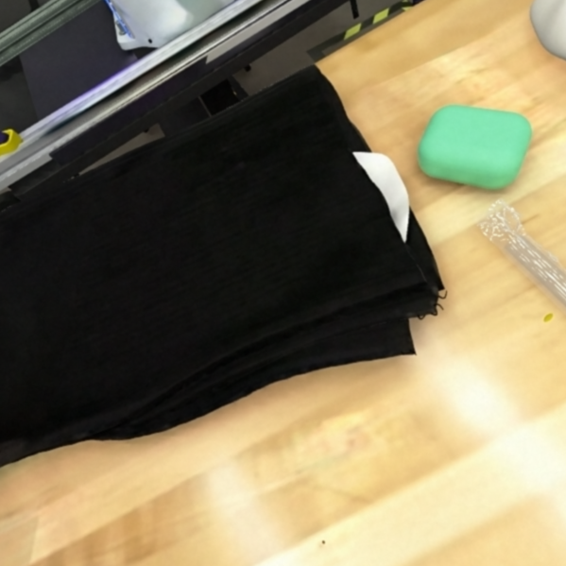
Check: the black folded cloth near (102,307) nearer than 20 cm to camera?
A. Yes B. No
B. No
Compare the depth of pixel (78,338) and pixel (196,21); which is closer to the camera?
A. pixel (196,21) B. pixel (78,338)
B. pixel (78,338)
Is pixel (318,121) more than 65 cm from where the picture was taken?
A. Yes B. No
B. No
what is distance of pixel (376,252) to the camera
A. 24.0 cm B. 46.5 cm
A. 24.0 cm
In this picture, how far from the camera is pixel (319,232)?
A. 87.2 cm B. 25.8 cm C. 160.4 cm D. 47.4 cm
B. 25.8 cm
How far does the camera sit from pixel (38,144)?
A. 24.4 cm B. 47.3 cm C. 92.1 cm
B. 47.3 cm
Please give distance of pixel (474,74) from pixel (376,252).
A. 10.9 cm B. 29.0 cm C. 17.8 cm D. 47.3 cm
C. 17.8 cm
